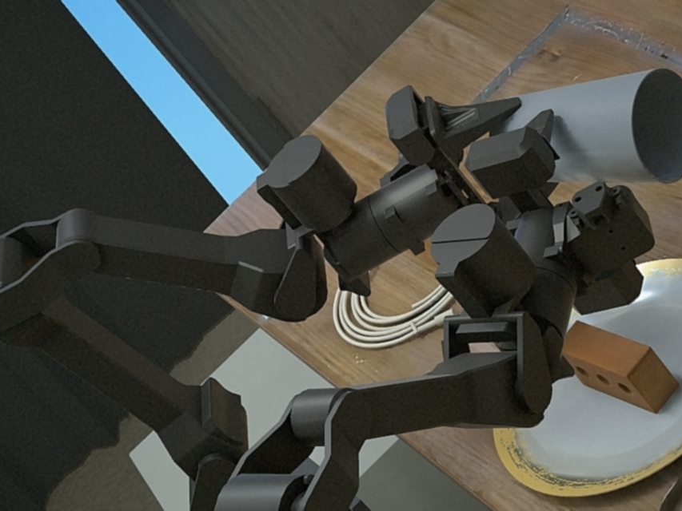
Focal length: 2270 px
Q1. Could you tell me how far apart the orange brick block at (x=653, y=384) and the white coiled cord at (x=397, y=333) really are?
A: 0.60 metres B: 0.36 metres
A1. B

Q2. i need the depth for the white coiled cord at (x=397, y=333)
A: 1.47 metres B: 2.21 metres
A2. B

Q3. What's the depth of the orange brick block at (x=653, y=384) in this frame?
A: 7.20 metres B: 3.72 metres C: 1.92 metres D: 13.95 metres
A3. C

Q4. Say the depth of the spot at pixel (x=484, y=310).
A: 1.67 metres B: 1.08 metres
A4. A

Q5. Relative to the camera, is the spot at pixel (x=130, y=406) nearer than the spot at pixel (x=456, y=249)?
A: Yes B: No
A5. B

